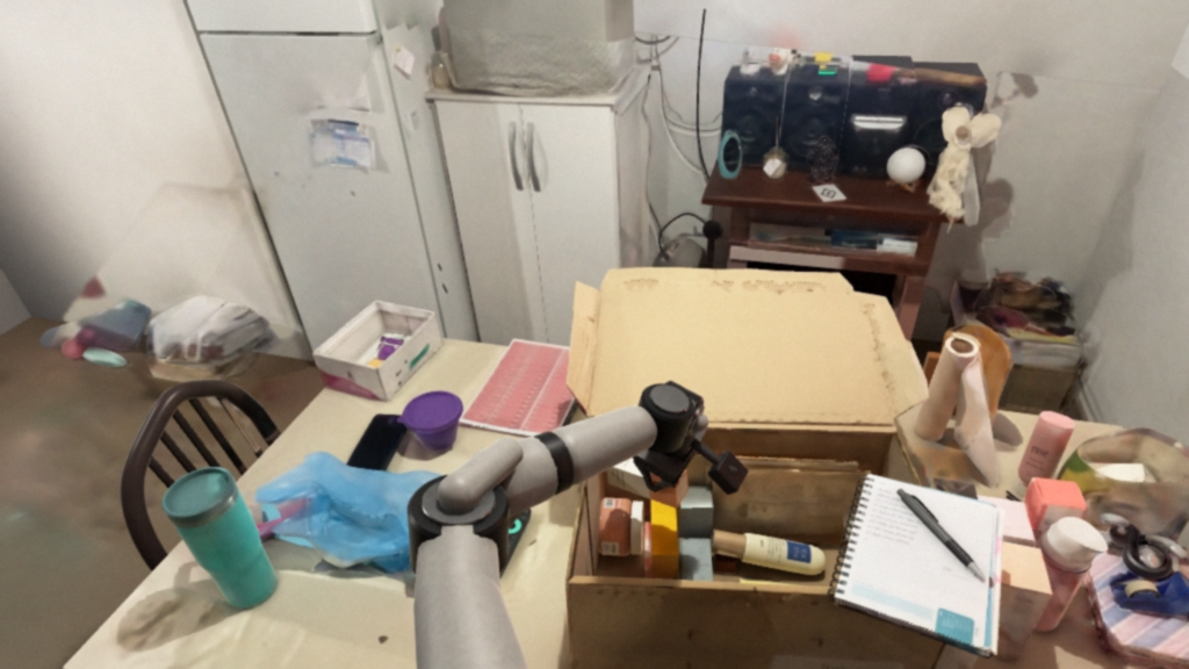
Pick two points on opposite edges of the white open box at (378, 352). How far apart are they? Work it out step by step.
Physical span ≈ 28.0 cm
Endpoints: (333, 390), (429, 310)
Apparent span = √((429 − 333)² + (390 − 310)²) = 125 px
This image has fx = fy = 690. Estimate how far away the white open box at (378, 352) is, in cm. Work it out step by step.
Depth = focal length × physical span / apparent span = 690 × 28.0 / 125 = 154.6 cm
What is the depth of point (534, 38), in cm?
216.7
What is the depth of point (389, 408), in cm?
149.4
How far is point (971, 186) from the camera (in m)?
2.030
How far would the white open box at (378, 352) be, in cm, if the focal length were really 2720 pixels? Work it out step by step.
Depth = focal length × physical span / apparent span = 2720 × 28.0 / 125 = 609.3 cm
